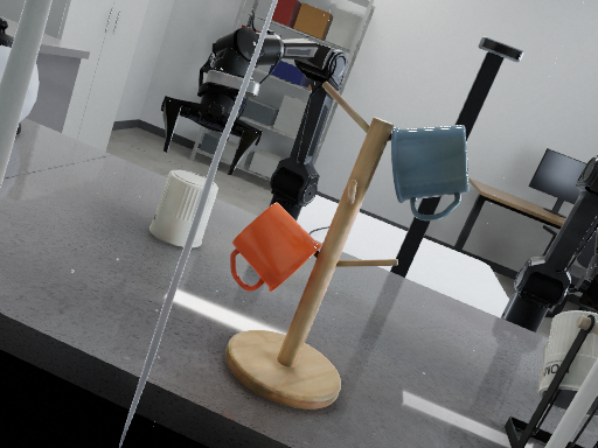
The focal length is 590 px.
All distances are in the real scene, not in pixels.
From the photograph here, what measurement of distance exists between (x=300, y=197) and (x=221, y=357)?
2.301 ft

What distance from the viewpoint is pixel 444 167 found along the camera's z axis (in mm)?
529

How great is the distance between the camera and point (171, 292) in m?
0.472

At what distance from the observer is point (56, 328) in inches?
22.14

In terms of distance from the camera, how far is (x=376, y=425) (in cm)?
60.8

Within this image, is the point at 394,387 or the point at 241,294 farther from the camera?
the point at 241,294

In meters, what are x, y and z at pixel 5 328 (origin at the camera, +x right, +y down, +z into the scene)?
(-0.277, 0.099, 0.555)

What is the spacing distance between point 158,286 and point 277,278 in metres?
0.205

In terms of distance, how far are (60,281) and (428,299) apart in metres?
0.660

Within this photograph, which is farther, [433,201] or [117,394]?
[433,201]

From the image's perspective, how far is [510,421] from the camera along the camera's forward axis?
69.5 centimetres

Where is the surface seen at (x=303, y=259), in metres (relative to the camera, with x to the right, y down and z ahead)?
(0.004, 0.035, 0.583)

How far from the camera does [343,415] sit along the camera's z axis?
602mm

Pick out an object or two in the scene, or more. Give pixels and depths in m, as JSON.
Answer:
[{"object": "wooden mug tree", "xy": [249, 355], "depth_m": 0.621}, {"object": "orange mug", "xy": [269, 236], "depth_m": 0.584}, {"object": "blue mug", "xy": [439, 167], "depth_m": 0.529}, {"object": "cup rack", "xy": [512, 422], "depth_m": 0.692}]

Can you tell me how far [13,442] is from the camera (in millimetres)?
642

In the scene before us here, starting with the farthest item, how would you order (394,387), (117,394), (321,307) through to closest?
(321,307) > (394,387) > (117,394)

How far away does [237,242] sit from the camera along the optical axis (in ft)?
1.958

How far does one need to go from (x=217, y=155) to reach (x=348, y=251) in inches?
41.31
